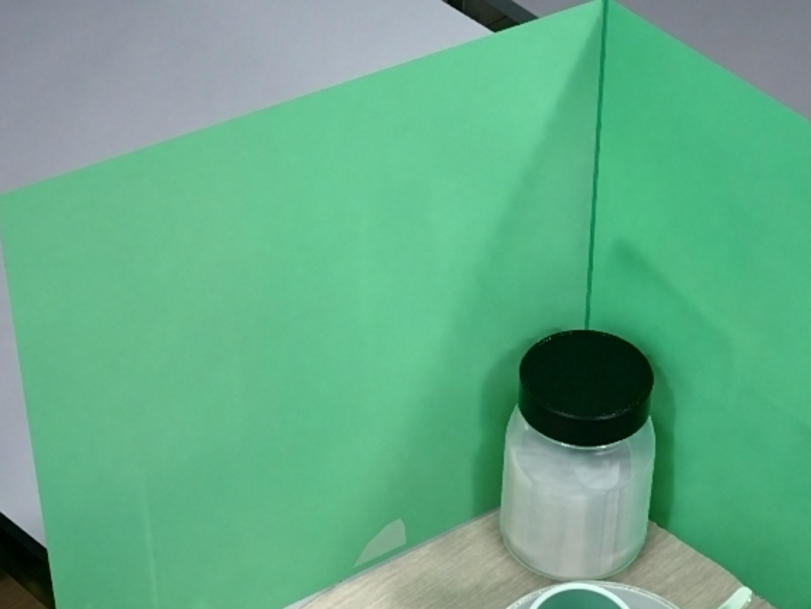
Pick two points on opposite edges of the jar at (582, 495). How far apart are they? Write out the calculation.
Real size ~ 11.2 cm
Edge pixels: (502, 488), (649, 502)
Size in pixels = sqrt((649 - 502)**2 + (502 - 488)**2) = 148 px
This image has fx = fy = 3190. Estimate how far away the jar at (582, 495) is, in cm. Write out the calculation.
Depth = focal length * real size / size in pixels = 3190 * 11.2 / 148 = 241.4 cm
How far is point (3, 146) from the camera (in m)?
2.818
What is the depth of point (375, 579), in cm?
243.8
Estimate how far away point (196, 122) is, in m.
2.858
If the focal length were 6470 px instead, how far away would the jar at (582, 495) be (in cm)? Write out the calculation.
Depth = focal length * real size / size in pixels = 6470 * 11.2 / 148 = 489.6 cm
